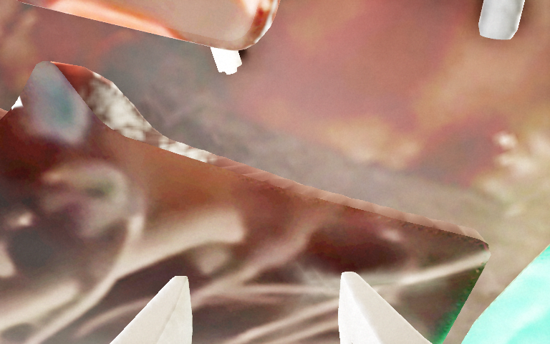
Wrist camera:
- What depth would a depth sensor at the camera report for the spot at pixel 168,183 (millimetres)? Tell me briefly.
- Around 154 mm.
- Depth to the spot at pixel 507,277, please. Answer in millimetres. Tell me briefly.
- That's 228 mm.
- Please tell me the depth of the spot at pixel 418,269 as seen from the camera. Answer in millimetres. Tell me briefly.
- 167 mm, roughly.
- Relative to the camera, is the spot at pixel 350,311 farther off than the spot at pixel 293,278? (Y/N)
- N.
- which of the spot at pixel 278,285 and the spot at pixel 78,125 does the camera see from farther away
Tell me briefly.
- The spot at pixel 278,285 is the farther one.
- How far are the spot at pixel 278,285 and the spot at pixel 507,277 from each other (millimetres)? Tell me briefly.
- The distance is about 112 mm.
